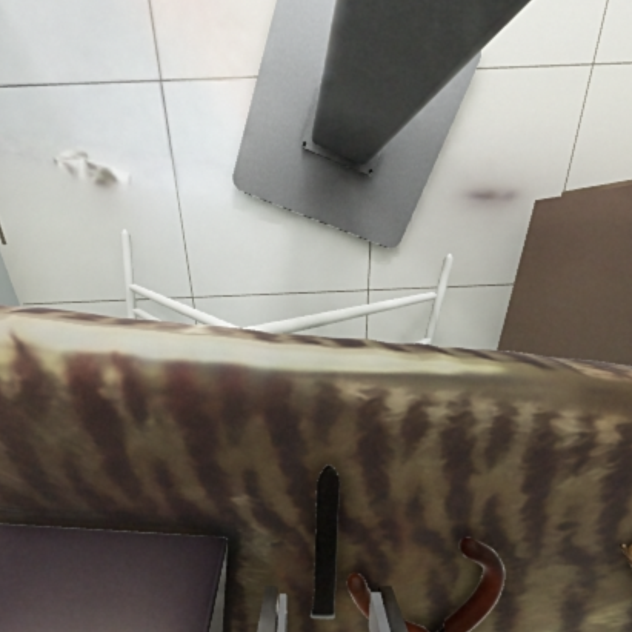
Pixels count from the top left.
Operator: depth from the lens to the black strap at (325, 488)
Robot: 119 mm
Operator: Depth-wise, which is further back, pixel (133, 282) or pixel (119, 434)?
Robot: pixel (133, 282)
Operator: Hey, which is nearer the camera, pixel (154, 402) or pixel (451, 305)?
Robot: pixel (154, 402)
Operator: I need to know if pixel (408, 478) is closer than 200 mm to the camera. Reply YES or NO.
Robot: YES
